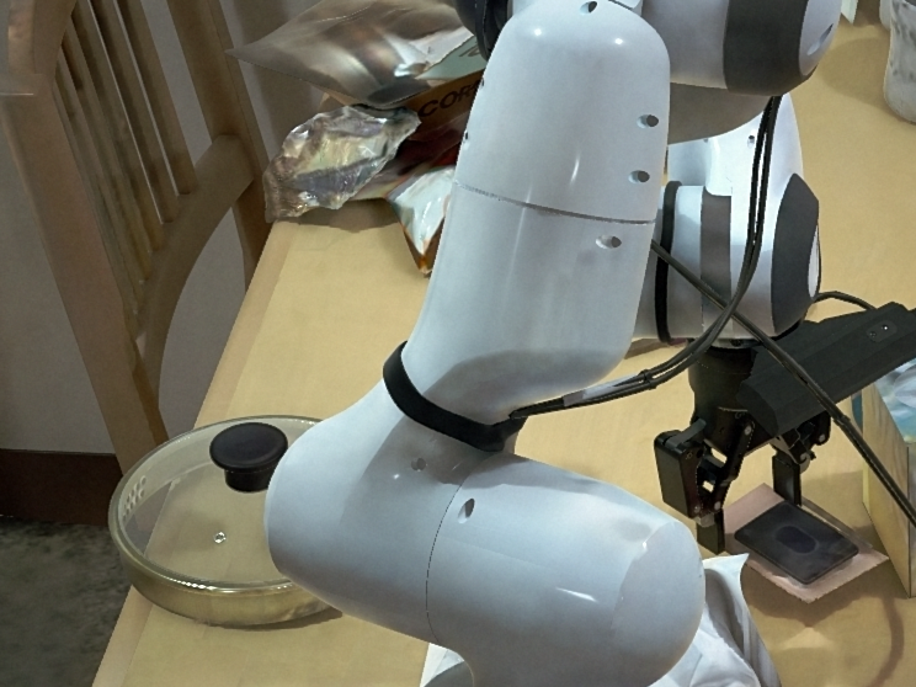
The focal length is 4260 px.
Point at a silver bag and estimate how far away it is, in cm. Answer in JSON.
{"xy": [323, 172], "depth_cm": 329.2}
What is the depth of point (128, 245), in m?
3.628
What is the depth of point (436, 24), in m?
3.332
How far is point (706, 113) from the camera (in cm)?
246.3
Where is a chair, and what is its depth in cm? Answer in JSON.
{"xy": [101, 232], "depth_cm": 351.8}
